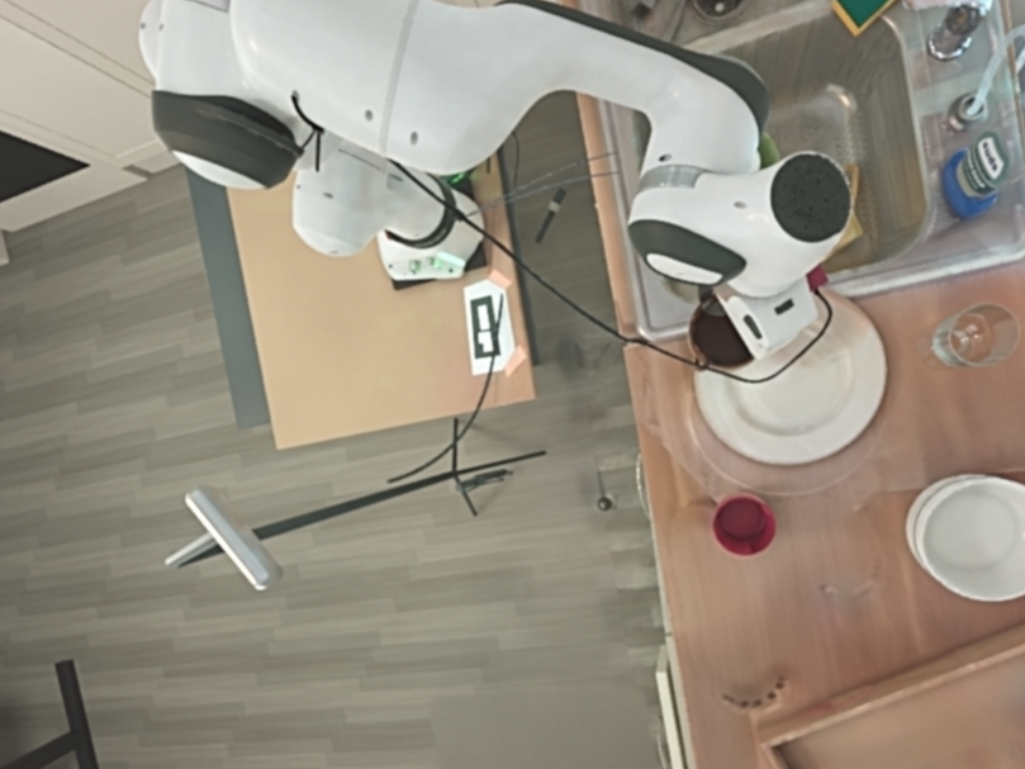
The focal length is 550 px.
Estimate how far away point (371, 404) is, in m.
1.178
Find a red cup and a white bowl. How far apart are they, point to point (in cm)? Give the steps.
Red cup: pixel (749, 537), depth ≈ 86.7 cm
White bowl: pixel (964, 539), depth ≈ 76.8 cm
Offset in the image plane ≈ 26.7 cm
Depth offset = 86.7 − 76.8 = 9.9 cm
Distance = √(offset in the image plane² + depth offset²) = √(26.7² + 9.9²) = 28.5 cm
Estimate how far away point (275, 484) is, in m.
2.167
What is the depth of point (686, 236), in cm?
46.7
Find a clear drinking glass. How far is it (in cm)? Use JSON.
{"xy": [961, 332], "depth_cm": 73.7}
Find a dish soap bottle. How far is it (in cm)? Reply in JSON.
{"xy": [985, 170], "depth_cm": 66.9}
